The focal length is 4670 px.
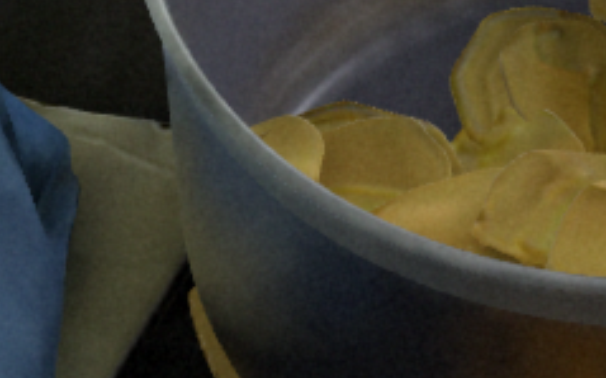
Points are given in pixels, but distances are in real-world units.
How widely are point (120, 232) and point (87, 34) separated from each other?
0.273ft

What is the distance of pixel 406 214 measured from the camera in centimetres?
116.9

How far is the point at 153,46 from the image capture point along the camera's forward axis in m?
1.283

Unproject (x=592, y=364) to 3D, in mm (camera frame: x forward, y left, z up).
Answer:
(1069, -66, -40)

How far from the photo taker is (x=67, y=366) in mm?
1194

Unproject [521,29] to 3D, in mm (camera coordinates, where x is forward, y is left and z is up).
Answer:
(1227, -57, 42)

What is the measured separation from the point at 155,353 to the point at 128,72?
104mm

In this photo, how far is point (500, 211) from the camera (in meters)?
1.144

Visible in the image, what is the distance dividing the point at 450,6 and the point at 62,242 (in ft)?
0.504

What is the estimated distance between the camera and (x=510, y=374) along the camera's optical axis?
3.541ft

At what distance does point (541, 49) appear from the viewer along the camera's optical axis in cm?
122.4

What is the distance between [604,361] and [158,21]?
13.3 cm

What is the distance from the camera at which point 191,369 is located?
3.939ft

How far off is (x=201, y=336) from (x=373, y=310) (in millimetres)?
117

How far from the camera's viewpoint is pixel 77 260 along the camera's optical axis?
1218 millimetres

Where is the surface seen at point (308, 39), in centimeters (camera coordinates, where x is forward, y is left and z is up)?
(126.5, -0.1, 4.1)

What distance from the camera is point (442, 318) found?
1073 millimetres

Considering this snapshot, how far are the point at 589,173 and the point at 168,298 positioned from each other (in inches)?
4.85
